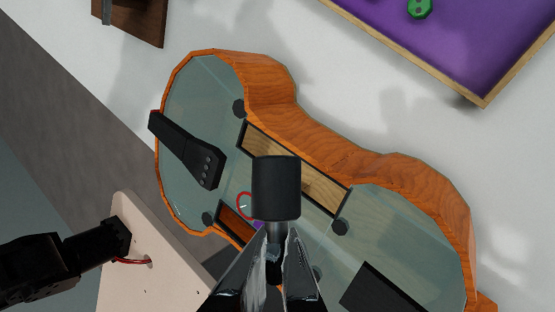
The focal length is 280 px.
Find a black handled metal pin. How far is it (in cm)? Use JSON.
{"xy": [269, 189], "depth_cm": 9.0}
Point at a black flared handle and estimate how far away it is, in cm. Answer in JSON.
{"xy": [208, 159], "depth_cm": 19.7}
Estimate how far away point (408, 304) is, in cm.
14.4
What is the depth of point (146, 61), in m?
0.34
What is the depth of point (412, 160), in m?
0.19
